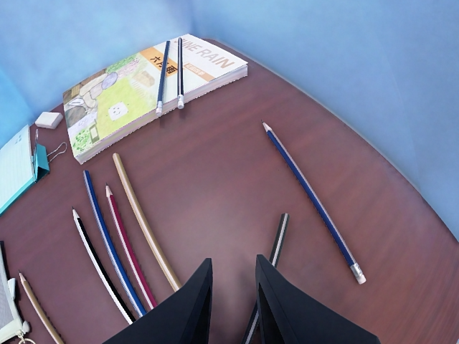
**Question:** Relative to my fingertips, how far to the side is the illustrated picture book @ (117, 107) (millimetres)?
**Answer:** The sideways correction needed to align the end effector with the illustrated picture book @ (117, 107) is 135 millimeters left.

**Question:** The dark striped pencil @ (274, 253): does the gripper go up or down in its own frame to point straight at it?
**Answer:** In the gripper's frame, pointing straight at the dark striped pencil @ (274, 253) requires the gripper to move down.

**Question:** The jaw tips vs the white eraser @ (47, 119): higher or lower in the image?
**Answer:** In the image, the jaw tips appear lower than the white eraser @ (47, 119).

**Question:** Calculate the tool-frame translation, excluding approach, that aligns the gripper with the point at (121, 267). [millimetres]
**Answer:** Depth aside, aligning with the point at (121, 267) needs a move of 88 millimeters left and 40 millimeters down.

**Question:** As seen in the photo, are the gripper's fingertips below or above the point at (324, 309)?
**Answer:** The gripper's fingertips appear above the point at (324, 309) in the photo.

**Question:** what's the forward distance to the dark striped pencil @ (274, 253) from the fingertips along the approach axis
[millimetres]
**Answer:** Measured along the approach axis, the fingertips are short of the dark striped pencil @ (274, 253) by 40 millimeters.

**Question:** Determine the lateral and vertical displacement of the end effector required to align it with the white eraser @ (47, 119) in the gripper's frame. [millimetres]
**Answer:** To aim the arm at the white eraser @ (47, 119), jog it 270 millimeters left and 75 millimeters up.

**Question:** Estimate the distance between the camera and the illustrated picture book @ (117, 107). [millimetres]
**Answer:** The illustrated picture book @ (117, 107) has a depth from the camera of 229 millimeters.

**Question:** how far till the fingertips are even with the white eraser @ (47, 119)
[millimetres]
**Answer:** The approach-axis offset between the TCP and the white eraser @ (47, 119) is 164 millimeters.

